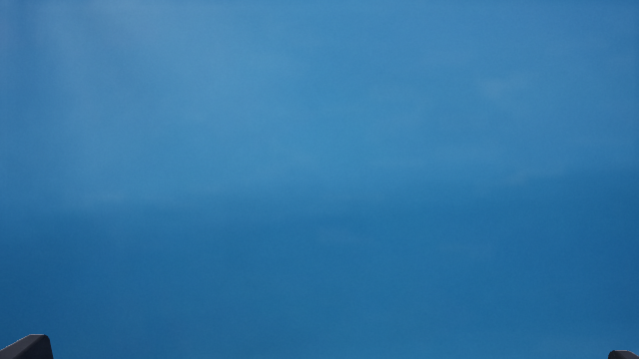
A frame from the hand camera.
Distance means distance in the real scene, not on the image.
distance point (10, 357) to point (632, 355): 92 millimeters
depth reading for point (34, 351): 106 millimeters
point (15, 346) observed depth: 105 millimeters
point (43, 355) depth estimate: 110 millimeters
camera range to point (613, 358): 110 millimeters
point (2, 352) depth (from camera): 102 millimeters
